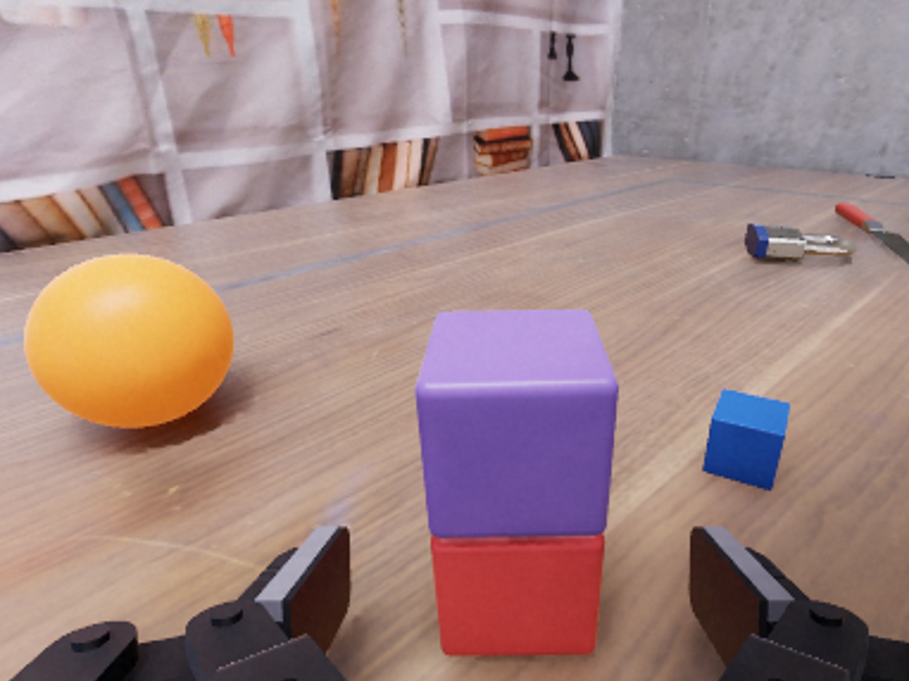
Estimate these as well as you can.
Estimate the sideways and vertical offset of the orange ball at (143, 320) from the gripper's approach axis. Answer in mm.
left by 143 and up by 59
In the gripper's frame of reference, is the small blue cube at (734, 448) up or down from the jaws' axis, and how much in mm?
up by 12
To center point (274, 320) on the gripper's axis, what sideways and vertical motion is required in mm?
left by 156 and up by 55
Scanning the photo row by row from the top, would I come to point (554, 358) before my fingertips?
yes
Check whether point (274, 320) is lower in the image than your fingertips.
no
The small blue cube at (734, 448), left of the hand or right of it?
right
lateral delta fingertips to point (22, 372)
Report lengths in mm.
left by 266
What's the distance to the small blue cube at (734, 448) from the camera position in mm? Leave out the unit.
202
